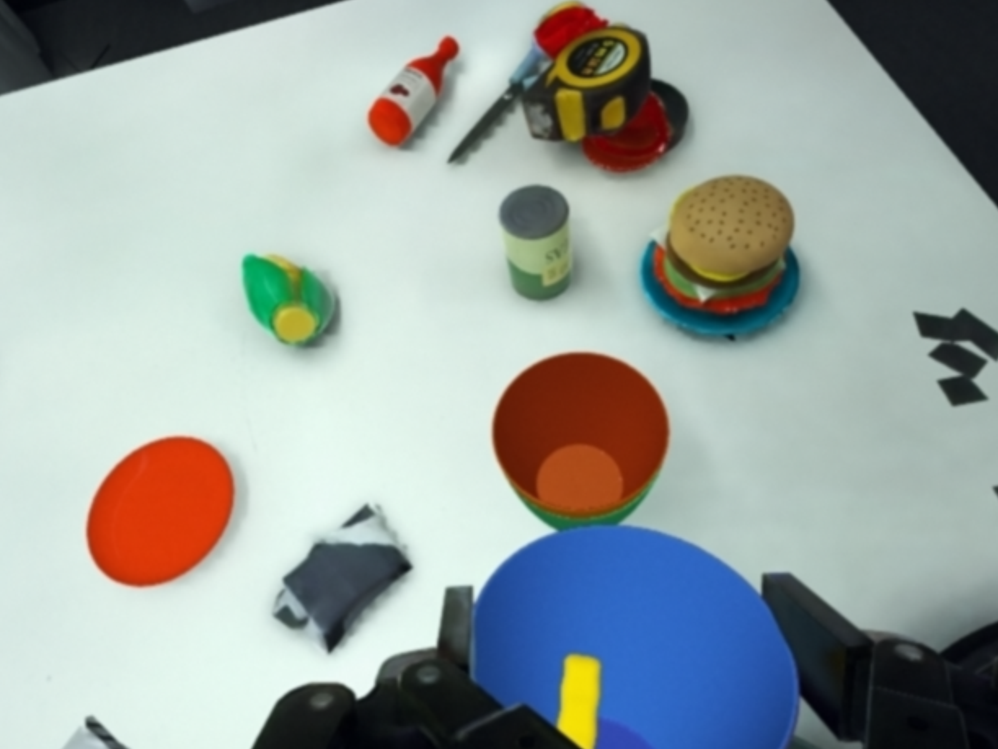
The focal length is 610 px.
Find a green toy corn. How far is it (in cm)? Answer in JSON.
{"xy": [289, 292], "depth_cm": 39.4}
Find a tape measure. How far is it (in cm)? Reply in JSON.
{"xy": [568, 93], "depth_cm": 40.8}
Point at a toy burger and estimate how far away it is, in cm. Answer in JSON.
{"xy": [718, 239], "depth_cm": 34.0}
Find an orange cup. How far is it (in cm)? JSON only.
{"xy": [607, 423], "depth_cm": 32.4}
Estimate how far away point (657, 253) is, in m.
0.395
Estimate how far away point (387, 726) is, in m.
0.105
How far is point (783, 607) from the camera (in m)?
0.145
